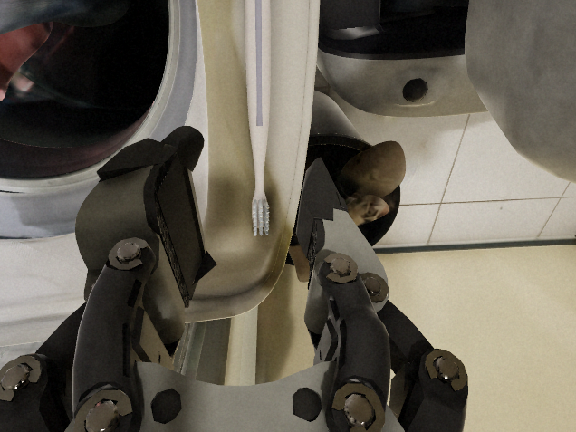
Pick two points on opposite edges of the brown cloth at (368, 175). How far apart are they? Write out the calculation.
Physical size ≈ 14.5 cm
Edge pixels: (341, 189), (404, 158)
Apparent size = sqrt((404 - 341)^2 + (189 - 158)^2) = 70 px
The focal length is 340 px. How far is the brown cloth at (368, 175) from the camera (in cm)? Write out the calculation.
Depth = focal length * physical size / apparent size = 340 * 14.5 / 70 = 70.4 cm
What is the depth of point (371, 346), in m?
0.06
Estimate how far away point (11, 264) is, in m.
0.32
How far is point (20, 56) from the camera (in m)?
0.42
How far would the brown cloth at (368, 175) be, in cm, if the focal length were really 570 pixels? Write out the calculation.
Depth = focal length * physical size / apparent size = 570 * 14.5 / 70 = 118.1 cm
